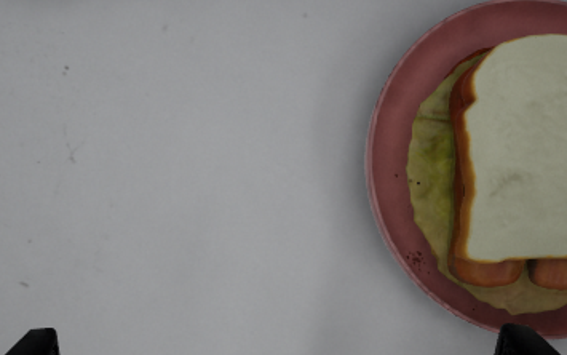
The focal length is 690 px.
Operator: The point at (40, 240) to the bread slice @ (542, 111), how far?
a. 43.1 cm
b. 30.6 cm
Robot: b
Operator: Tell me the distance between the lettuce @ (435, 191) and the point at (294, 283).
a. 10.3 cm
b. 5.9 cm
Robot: a
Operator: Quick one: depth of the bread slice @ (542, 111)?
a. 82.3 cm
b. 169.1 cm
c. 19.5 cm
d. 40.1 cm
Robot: d
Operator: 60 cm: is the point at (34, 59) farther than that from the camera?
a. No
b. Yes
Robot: a
